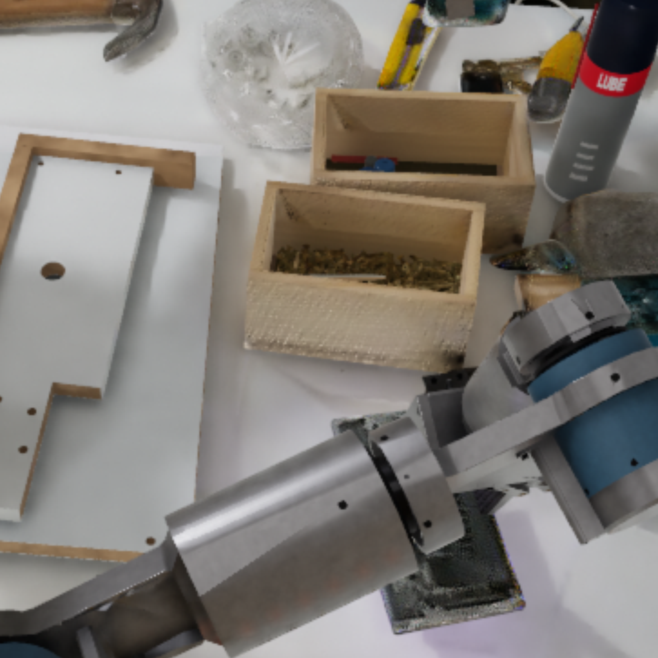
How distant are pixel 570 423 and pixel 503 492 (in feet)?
0.916

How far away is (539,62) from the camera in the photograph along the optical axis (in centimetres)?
150.5

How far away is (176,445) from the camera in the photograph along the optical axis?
1.195 metres

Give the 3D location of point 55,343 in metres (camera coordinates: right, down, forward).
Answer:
(-0.198, 0.010, 1.222)

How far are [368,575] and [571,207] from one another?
69.0 cm

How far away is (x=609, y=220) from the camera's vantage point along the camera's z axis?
135.8cm

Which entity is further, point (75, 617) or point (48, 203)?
point (48, 203)

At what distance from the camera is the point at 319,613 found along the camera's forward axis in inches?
29.64

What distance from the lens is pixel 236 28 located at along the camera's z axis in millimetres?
1485

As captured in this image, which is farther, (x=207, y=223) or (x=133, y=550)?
(x=207, y=223)

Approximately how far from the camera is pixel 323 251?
132.9 cm

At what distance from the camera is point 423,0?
1.540 m

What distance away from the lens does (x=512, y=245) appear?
135.8 cm

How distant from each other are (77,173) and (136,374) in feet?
0.634

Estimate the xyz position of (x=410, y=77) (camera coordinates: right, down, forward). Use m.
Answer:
(0.070, -0.217, 1.475)

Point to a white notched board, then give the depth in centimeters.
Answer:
(44, 325), 123.2 centimeters

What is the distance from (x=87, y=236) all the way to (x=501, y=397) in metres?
0.531
